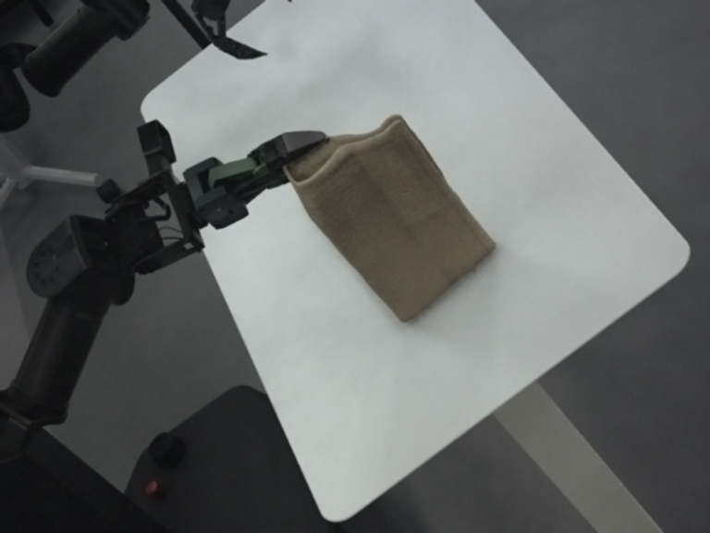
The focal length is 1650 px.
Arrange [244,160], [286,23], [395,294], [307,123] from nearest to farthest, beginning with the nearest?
[244,160], [395,294], [307,123], [286,23]

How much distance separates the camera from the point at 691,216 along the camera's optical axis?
3.24 metres

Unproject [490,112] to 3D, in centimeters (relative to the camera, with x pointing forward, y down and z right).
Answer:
(248.0, -23.2, 20.4)

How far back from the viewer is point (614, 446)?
9.825 feet

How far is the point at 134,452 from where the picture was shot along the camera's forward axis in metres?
3.71

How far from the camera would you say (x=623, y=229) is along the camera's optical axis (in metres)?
2.18

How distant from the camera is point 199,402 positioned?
369.5 centimetres

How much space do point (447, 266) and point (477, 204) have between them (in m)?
0.16

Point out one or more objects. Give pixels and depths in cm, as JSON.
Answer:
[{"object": "folded brown towel", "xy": [393, 249], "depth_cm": 213.9}]

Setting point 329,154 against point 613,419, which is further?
point 613,419

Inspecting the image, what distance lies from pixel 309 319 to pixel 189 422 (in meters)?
0.83

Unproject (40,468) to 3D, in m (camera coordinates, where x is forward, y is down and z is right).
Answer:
(2.676, 0.328, -0.511)

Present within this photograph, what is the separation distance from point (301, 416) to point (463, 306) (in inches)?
10.80

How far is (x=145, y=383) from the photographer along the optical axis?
3842mm

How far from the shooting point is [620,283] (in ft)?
6.96

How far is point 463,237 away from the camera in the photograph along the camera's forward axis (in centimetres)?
220.1

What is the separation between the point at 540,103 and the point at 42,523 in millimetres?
1078
